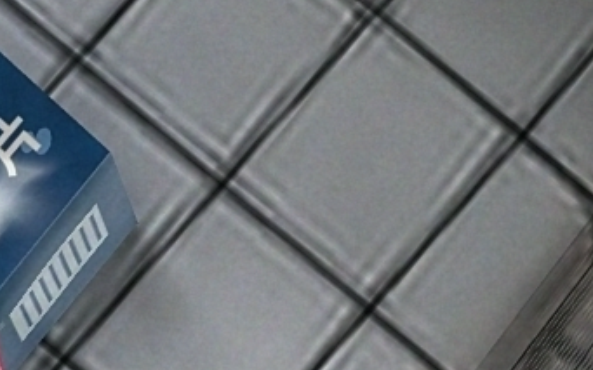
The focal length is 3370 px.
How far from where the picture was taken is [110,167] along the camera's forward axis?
2.082 feet

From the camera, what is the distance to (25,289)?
0.633 metres

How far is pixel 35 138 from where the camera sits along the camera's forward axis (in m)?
0.627

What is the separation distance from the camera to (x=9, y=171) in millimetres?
625

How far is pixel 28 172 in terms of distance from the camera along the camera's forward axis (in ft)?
2.052

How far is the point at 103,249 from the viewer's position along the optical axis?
2.199 feet

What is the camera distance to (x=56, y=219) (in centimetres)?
62.6

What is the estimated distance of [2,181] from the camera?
2.049ft

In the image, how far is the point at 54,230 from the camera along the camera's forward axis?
62.7 centimetres

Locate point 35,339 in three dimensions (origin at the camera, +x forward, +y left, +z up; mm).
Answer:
(669, 52, -31)
